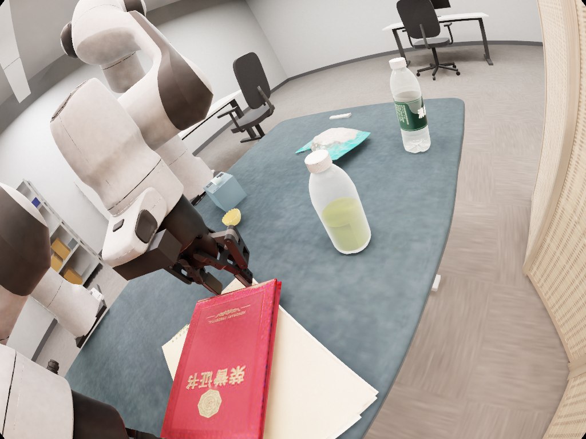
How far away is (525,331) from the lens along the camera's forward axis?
59.7cm

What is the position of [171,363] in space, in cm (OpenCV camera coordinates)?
(-20.2, 24.0, 33.5)

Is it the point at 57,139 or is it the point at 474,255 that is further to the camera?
the point at 474,255

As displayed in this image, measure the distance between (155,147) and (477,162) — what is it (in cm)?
174.0

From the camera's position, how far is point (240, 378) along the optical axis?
23.9 cm

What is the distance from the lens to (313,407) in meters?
0.218

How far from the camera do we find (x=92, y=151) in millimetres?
176

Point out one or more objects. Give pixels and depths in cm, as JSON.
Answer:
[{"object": "blue box", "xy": [231, 188], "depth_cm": 60.8}, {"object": "clear water bottle", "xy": [400, 90], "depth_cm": 37.5}, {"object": "translucent bottle", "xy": [345, 203], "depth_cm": 29.9}, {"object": "red certificate folder", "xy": [211, 368], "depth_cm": 26.6}]

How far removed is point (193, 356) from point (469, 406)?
922mm

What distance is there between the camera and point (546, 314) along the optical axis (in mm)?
576

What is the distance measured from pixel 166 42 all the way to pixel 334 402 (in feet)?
1.591

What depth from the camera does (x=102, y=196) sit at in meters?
0.209

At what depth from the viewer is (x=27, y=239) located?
0.109m

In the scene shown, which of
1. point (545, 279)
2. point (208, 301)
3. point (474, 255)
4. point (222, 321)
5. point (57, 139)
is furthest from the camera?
point (474, 255)

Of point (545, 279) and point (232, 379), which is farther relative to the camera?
point (545, 279)

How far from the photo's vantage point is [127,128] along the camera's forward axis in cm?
20.1

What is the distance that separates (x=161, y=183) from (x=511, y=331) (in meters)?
1.162

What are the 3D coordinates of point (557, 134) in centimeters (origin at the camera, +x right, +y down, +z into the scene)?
(82.1, -26.4, 42.5)
